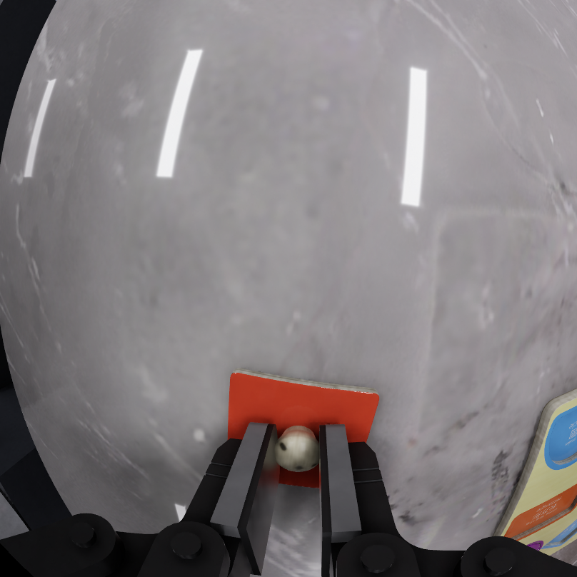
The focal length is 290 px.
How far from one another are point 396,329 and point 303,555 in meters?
0.119

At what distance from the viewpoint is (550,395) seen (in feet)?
0.243

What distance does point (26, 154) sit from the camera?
0.256ft

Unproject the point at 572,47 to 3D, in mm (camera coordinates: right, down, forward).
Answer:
(115, -96, 47)

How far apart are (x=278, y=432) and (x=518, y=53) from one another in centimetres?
14.8

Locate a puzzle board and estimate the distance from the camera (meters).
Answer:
[547,494], 0.077 meters

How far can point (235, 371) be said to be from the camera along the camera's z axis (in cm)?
7.9

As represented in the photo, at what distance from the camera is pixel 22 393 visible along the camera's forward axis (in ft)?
0.327

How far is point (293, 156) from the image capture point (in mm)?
70

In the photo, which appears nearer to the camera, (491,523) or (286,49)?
(286,49)

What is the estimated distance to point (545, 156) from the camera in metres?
0.060

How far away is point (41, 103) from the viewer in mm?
74

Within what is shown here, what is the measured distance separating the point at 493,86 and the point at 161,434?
160mm

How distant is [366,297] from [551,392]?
3.39 inches

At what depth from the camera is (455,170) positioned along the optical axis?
6.6 centimetres

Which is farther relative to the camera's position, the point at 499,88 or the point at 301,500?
the point at 301,500

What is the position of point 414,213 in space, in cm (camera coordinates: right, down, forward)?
(3.2, -1.9, 6.9)

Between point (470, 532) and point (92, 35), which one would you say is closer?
point (92, 35)
